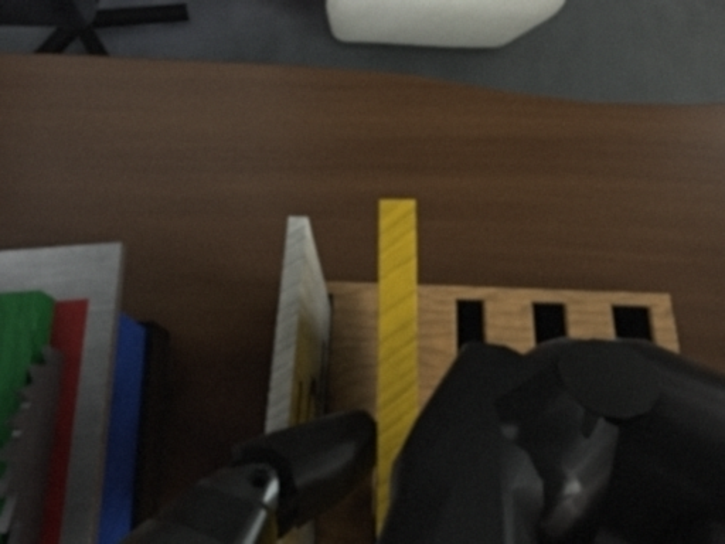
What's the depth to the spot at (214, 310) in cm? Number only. 28.4
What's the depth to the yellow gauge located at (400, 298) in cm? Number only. 11.4
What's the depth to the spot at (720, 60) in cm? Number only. 127.1
